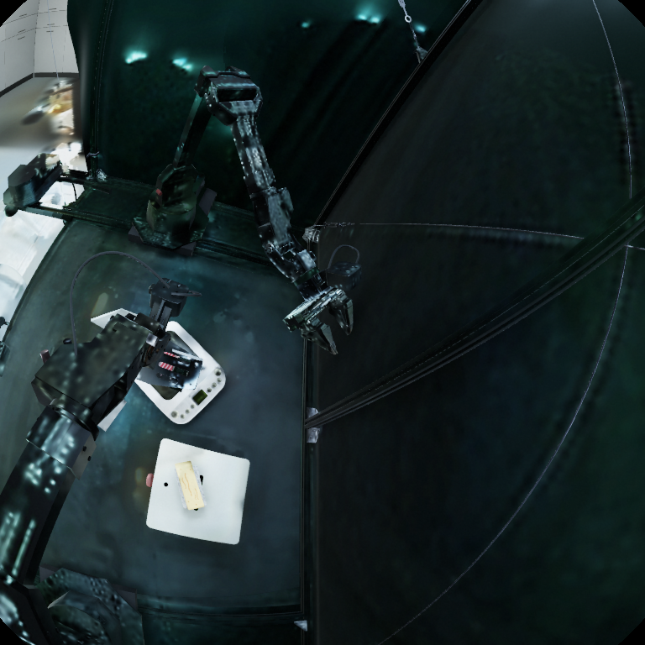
What depth would a depth sensor at the camera report for pixel [86, 432]? In inches, please. Format: JSON
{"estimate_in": 6.4}
What depth would a depth sensor at the camera report for pixel [249, 110]? In inches, please. Format: JSON
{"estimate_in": 16.1}
What depth would a depth sensor at the camera report for pixel [208, 100]? In inches, please. Format: JSON
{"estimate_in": 14.5}
What depth would a depth sensor at the camera report for pixel [180, 197]? In inches, please. Format: JSON
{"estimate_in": 25.5}
What depth would a depth sensor at the camera report for pixel [97, 413]? In inches, please. Format: JSON
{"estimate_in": 7.5}
What depth would a depth sensor at the camera report for pixel [274, 220]? In inches, please. Format: JSON
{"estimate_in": 19.1}
